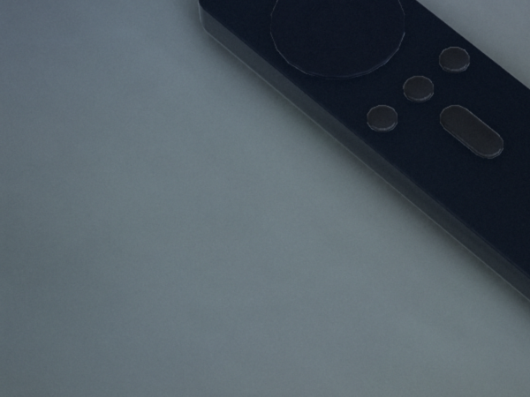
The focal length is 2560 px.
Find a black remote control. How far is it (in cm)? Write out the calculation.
Pixel: (463, 131)
Edges: (422, 212), (527, 86)
Apparent size = √((527 - 422)² + (212 - 86)²) = 164 px
True size ≈ 3.8 cm
Depth = focal length × true size / apparent size = 2560 × 3.8 / 164 = 59.3 cm
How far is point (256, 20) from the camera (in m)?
0.586
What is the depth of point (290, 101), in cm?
58.5
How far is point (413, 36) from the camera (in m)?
0.583
